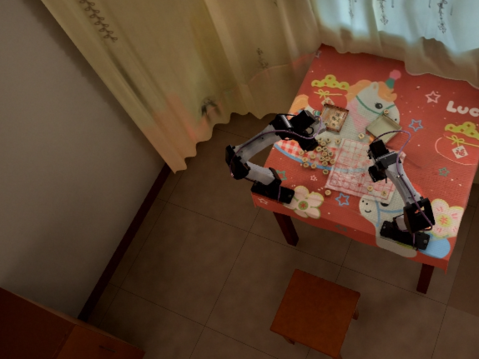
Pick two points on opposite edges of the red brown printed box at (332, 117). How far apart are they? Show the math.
True size ~ 12.9 cm
Edge pixels: (319, 113), (344, 121)
Apparent size = sqrt((344 - 319)**2 + (121 - 113)**2) = 26 px
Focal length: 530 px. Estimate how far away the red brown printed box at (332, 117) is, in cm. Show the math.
Depth = focal length * true size / apparent size = 530 * 12.9 / 26 = 263.0 cm
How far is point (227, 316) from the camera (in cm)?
298.1
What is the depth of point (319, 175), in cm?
242.6
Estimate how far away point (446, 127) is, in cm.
243.2
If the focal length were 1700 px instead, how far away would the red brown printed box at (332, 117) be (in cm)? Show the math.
Depth = focal length * true size / apparent size = 1700 * 12.9 / 26 = 843.5 cm
